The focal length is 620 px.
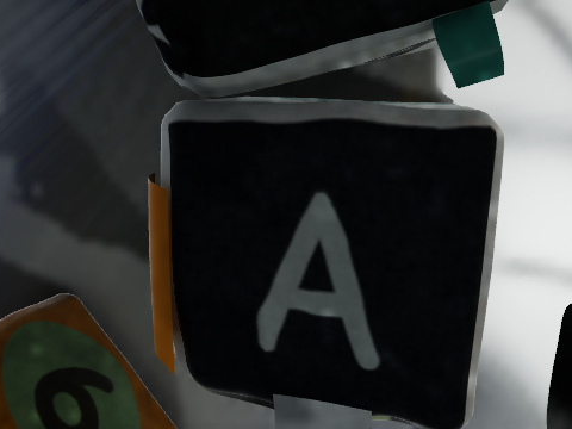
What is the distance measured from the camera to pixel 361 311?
0.143 metres

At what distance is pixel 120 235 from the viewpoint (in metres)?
0.240

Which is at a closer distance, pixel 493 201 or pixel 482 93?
pixel 493 201

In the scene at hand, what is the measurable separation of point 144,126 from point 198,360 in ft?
0.342

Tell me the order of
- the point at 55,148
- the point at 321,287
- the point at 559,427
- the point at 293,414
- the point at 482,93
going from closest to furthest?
the point at 559,427 < the point at 293,414 < the point at 321,287 < the point at 482,93 < the point at 55,148

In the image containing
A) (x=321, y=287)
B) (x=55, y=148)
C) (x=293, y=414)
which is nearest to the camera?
(x=293, y=414)

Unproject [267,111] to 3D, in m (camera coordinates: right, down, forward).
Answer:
(-0.004, -0.023, 0.141)

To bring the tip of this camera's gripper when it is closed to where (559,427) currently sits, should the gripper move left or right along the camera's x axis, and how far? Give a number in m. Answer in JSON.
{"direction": "right", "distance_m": 0.042}

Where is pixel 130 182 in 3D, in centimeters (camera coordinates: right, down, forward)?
(-5.9, -1.2, 23.5)

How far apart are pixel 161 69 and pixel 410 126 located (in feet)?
0.396

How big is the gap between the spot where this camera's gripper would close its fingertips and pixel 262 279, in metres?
0.049

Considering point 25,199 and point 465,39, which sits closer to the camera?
point 465,39

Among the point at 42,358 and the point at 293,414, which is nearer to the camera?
the point at 293,414

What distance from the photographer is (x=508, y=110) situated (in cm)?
20.6

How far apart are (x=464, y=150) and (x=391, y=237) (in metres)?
0.024

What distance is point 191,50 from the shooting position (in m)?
0.136

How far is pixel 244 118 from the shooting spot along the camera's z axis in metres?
0.140

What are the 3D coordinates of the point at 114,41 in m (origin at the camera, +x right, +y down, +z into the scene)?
(-0.062, -0.063, 0.226)

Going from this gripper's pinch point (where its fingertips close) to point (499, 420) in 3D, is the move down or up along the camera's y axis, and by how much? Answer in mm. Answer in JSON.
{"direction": "down", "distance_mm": 56}

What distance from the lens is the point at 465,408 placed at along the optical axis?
147 mm

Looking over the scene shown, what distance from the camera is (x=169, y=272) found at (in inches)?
6.15

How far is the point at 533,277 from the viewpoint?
215 millimetres

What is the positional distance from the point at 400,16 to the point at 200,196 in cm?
6.0

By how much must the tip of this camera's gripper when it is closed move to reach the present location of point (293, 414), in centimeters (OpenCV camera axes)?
(0.8, 2.1, 2.7)

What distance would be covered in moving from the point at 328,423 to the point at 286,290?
0.110 feet

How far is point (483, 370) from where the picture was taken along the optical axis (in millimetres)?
224
